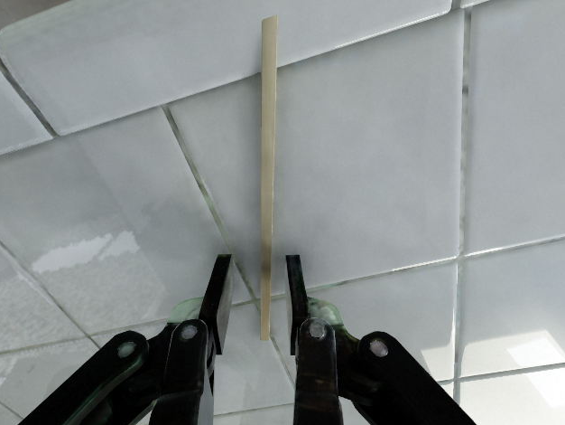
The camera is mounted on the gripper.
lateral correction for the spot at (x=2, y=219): 0.124 m left
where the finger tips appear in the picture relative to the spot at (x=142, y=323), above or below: above
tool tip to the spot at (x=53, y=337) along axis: 0.006 m
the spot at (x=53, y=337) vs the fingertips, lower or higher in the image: lower
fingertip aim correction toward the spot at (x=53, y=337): 0.132 m left; 0.062 m down
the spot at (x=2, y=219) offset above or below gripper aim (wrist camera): 0.026 m up
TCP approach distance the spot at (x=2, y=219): 0.005 m
